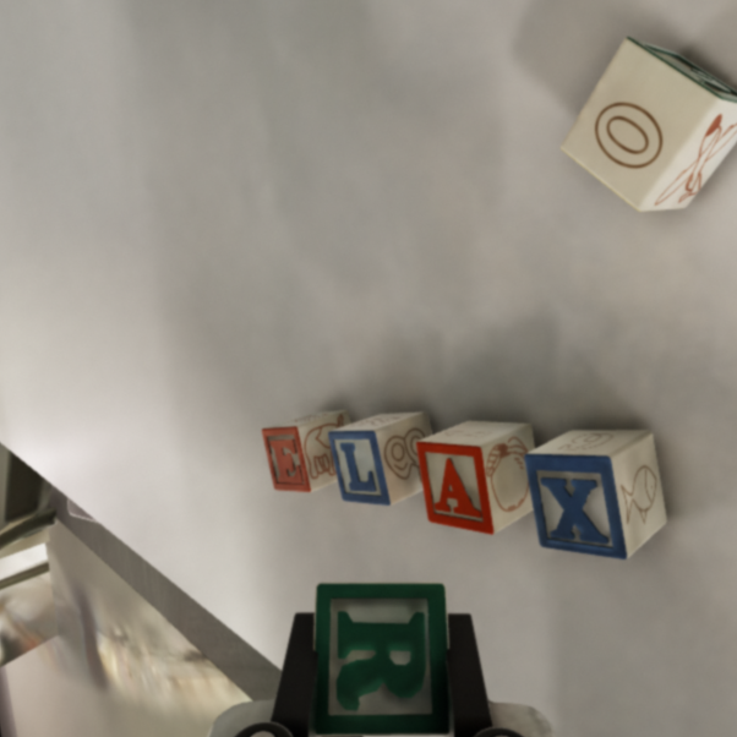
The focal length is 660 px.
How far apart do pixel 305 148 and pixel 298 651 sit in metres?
0.22

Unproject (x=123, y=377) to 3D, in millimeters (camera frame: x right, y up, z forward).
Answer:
(-185, -6, 501)

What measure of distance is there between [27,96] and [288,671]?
0.56 m

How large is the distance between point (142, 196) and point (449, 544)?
295 mm

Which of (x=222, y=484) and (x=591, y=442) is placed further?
(x=222, y=484)

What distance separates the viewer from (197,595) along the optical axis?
47.4 cm

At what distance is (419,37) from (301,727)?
8.69 inches

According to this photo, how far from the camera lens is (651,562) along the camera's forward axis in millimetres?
211

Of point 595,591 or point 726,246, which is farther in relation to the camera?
point 595,591

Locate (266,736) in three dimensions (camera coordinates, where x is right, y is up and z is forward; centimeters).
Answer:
(-1.8, -6.4, 11.8)

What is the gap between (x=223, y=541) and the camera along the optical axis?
0.43 m

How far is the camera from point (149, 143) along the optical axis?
0.40 metres

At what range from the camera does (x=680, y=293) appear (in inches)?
7.34

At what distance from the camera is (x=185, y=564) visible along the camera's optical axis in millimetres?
480

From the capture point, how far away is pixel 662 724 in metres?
0.22

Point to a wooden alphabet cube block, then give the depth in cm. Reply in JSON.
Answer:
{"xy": [396, 654], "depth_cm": 14.6}

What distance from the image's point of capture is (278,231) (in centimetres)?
32.2

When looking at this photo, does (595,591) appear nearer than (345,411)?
Yes
